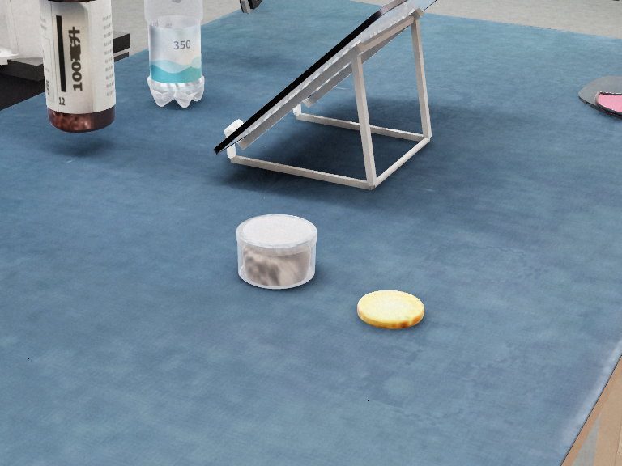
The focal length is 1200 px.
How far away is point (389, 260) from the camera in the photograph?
0.958 meters

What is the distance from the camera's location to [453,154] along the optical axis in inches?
46.47

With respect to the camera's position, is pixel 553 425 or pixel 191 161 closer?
pixel 553 425

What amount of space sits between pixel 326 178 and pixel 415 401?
379 mm

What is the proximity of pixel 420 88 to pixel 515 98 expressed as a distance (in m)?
0.200

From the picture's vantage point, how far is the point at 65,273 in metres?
0.926

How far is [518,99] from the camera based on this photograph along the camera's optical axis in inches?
52.90

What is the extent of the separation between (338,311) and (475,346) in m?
0.106

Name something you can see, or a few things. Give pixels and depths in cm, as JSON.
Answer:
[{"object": "easel", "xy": [374, 41], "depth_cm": 108.2}, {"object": "small clear jar", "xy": [270, 271], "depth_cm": 89.9}, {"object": "clear water bottle", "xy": [168, 23], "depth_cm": 124.6}, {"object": "yellow round lid", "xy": [382, 302], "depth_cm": 87.4}]

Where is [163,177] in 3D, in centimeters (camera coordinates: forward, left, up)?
(111.2, 13.7, 5.1)

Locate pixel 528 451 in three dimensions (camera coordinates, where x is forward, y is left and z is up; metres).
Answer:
(0.719, -0.131, -0.131)

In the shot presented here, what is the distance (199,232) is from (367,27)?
218 mm

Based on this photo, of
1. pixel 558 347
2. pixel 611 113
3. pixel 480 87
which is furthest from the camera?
pixel 480 87

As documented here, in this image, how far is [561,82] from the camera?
1.402 meters

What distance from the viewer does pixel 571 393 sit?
780 mm

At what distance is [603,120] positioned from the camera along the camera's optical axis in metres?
1.280

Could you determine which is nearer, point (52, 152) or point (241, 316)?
point (241, 316)

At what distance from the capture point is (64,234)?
39.11 inches
